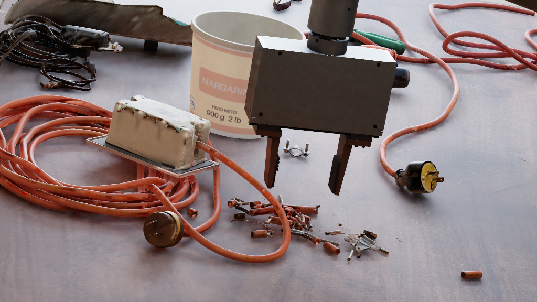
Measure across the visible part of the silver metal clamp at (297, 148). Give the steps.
Actual size: about 2.8 cm
Edge pixels: (285, 146), (308, 151)
Size in the image = sqrt((308 - 285)^2 + (151 - 146)^2) = 24 px
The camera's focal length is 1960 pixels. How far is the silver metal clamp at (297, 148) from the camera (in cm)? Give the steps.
Depth = focal length * actual size / size in the image = 1960 * 2.8 / 24 = 228.7 cm
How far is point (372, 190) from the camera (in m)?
2.203
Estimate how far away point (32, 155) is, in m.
2.087
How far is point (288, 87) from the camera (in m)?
2.033
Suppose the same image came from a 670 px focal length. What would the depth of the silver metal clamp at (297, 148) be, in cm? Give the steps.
Depth = focal length * actual size / size in the image = 670 * 2.8 / 24 = 78.2 cm
